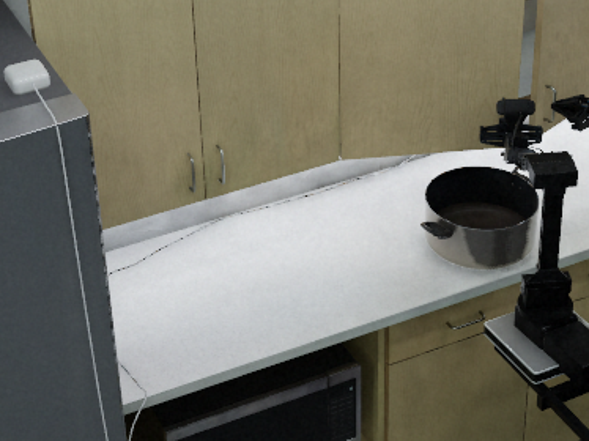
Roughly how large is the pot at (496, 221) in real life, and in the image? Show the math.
True size ≈ 29.4 cm
Edge pixels: (424, 217), (538, 217)
Apparent size = 538 − 424 = 114 px
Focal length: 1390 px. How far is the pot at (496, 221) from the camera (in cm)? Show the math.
Depth = focal length × true size ÷ apparent size = 1390 × 29.4 ÷ 114 = 358.5 cm
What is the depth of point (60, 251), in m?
2.852
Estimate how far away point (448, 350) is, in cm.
372.5
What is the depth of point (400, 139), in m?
3.547
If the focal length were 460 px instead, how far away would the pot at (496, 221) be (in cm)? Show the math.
Depth = focal length × true size ÷ apparent size = 460 × 29.4 ÷ 114 = 118.6 cm
